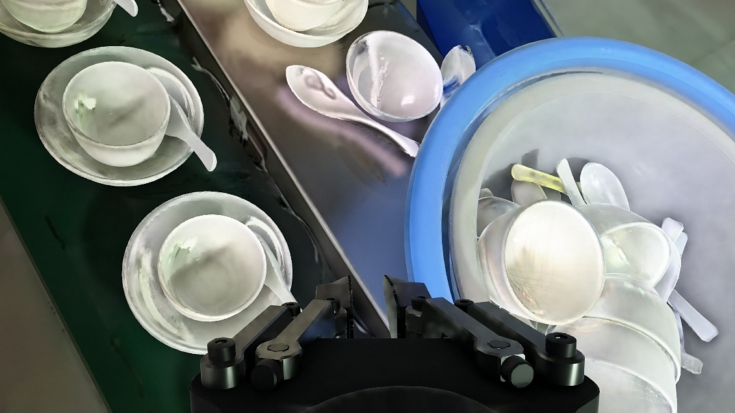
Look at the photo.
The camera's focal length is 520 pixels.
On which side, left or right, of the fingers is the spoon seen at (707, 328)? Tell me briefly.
Hmm, right.
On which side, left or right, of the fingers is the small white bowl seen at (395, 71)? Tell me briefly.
Hmm, right.
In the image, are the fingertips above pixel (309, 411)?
Yes.
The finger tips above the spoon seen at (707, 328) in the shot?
Yes.
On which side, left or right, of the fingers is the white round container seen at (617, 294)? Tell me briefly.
Hmm, right.
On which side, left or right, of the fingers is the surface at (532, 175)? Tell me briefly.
Hmm, right.
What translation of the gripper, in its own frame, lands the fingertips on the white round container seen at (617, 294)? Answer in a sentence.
Move the gripper 16.4 cm to the right, 3.8 cm down and 9.9 cm forward.
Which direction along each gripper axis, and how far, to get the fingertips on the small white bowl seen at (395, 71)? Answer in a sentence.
Move 3.7 cm to the right, 11.7 cm up and 26.0 cm forward.
